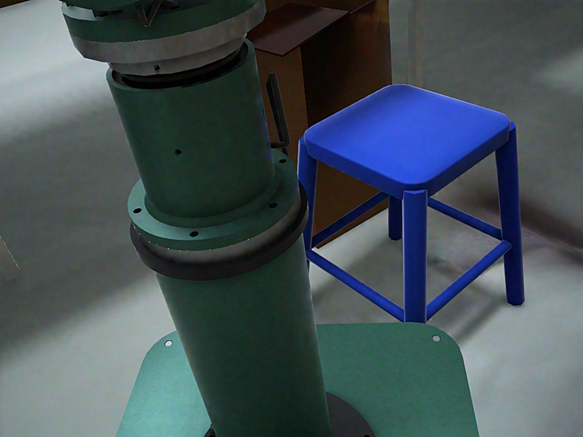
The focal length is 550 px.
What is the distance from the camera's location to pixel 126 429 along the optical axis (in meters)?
0.78

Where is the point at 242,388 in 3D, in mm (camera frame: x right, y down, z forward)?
(-44, 151, 485)

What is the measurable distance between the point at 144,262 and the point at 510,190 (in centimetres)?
78.6

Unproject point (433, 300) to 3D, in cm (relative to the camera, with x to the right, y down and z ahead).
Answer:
(25.6, 14.8, 98.2)

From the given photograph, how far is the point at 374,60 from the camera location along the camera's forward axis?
48.43 inches

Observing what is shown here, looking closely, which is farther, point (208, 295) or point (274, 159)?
point (274, 159)

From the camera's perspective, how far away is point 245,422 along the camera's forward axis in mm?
519

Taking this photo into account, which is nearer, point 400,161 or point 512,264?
point 400,161

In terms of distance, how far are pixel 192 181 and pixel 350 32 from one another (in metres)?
0.88

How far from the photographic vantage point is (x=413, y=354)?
0.82 m

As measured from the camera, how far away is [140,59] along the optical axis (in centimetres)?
30.5

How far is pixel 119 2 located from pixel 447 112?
31.11 inches

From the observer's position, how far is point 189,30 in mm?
300

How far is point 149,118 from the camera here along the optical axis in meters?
0.34

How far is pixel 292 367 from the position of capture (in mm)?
492

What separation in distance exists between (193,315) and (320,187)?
89.9 cm

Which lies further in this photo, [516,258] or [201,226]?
[516,258]
